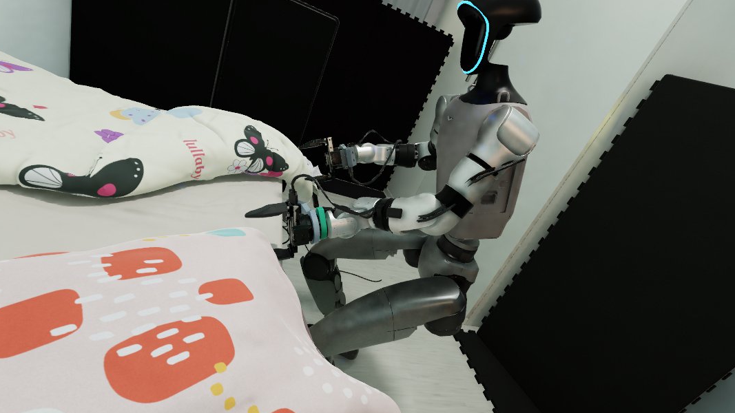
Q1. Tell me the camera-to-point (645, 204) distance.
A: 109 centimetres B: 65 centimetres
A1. A

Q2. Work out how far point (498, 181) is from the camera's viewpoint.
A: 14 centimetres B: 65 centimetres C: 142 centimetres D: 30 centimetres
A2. B

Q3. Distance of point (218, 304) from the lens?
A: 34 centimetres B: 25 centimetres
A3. A

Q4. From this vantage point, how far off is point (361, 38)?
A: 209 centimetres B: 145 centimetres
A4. A

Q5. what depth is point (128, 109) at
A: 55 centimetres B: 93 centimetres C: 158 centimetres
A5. B

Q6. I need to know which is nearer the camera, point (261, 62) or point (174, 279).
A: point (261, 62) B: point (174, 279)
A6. B

